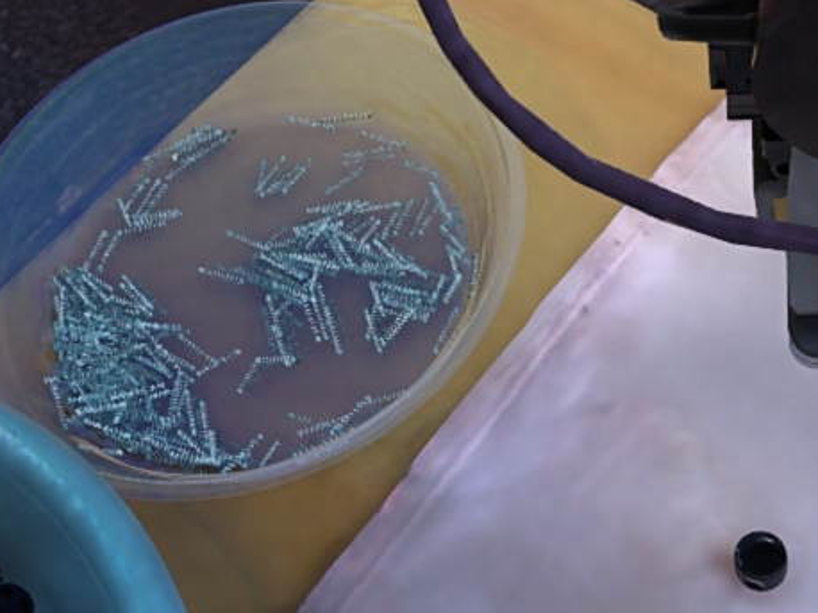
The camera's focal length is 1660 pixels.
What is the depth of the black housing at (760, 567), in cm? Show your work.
Real size ≈ 1.8 cm
Opposite edges: (760, 530), (760, 591)
Size in pixels = 591 − 530 = 61 px
Depth = focal length × real size / size in pixels = 1660 × 1.8 / 61 = 49.0 cm
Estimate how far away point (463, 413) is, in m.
0.569
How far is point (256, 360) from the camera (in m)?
0.592
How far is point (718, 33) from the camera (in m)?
0.359
